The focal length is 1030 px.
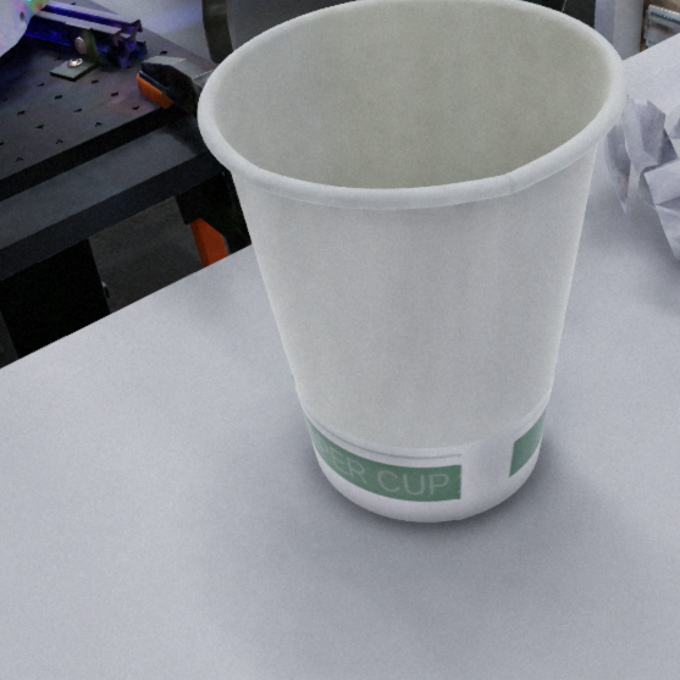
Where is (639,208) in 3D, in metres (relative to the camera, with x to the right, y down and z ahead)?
(0.101, -0.045, 0.355)

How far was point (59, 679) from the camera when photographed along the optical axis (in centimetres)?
23.4

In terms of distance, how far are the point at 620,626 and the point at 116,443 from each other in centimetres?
14.1

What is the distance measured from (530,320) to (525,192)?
0.122 feet

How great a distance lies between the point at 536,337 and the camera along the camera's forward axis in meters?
0.225

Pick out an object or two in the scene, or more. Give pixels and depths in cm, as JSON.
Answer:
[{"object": "white paper cup", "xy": [365, 136], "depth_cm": 26.3}]

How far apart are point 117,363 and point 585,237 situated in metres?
0.158

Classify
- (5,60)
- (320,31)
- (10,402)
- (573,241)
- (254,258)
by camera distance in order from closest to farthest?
1. (573,241)
2. (320,31)
3. (10,402)
4. (254,258)
5. (5,60)

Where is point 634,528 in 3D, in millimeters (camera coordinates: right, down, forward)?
(70, 45, 254)

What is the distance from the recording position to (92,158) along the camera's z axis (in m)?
0.574

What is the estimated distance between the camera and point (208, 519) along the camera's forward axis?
266 millimetres

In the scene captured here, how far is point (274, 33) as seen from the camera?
238 millimetres

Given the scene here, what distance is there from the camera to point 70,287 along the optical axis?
2.134ft

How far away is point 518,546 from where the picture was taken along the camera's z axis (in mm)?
253

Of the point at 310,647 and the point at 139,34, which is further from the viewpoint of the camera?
the point at 139,34

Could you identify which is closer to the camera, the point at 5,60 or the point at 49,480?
the point at 49,480

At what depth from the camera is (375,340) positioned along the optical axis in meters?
0.213

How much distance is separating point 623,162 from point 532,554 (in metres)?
0.153
